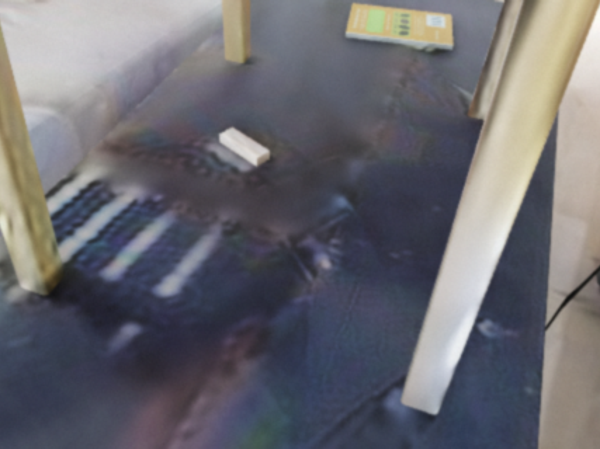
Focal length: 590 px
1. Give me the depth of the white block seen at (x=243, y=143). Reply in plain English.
31.7 in from the camera.
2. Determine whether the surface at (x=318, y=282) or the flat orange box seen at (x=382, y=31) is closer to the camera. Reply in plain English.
Closer: the surface at (x=318, y=282)
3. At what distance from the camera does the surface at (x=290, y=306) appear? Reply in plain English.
Maybe 24.7 in.
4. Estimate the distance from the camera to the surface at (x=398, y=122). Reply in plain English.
Close to 35.0 in.
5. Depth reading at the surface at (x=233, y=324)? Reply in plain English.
The surface at (x=233, y=324) sits about 23.9 in away.
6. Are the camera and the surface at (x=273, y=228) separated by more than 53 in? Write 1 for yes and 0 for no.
0
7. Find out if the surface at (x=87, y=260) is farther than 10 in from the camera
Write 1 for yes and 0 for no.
1
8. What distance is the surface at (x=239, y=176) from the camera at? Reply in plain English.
30.7 in.
